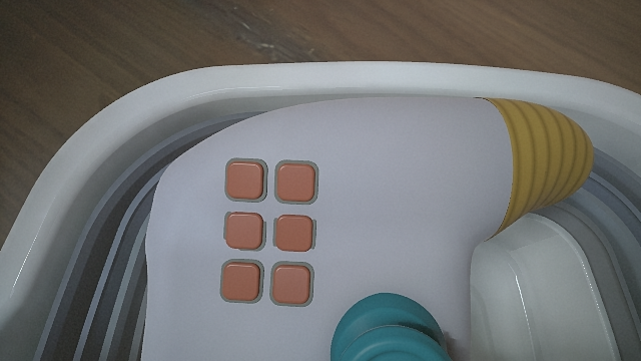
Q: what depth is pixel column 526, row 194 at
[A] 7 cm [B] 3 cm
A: [A]
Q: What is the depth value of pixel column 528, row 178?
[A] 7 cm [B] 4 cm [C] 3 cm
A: [A]
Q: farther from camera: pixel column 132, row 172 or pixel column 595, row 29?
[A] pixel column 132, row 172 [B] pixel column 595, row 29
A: [B]
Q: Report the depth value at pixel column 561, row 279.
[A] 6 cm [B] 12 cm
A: [B]
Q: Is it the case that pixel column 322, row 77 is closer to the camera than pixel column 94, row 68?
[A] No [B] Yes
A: [B]
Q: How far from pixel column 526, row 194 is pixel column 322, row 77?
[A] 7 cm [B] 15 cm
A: [A]
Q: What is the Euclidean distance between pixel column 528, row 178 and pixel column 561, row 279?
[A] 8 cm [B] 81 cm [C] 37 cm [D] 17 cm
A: [A]
